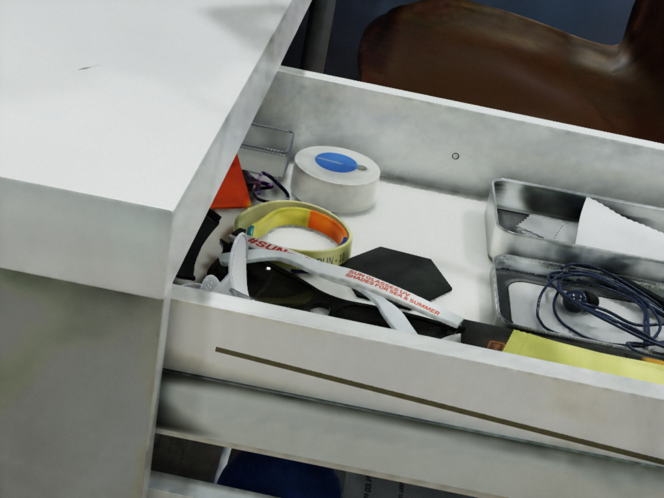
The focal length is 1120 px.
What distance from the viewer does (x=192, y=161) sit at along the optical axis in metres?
0.39

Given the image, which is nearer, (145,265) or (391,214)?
(145,265)

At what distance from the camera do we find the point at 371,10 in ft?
6.39

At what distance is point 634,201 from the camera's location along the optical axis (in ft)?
2.49

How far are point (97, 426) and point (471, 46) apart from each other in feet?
3.78

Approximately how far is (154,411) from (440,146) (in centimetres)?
34.0

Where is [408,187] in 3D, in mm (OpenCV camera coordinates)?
(52, -42, 758)

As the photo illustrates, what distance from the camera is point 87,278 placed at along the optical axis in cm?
37.0

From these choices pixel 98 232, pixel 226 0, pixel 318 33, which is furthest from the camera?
pixel 318 33

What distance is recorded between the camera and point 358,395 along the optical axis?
0.48 m

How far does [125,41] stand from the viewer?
0.49m

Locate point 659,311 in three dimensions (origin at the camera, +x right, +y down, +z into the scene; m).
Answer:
(0.189, 0.036, 0.644)

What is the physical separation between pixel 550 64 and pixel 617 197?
82.7 centimetres

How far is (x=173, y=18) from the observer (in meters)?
0.53

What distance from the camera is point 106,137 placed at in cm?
39.5

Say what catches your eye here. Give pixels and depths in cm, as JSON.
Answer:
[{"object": "earphones", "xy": [581, 301], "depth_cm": 63.3}]

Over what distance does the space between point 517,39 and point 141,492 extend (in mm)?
1202

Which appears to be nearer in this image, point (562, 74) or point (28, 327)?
point (28, 327)
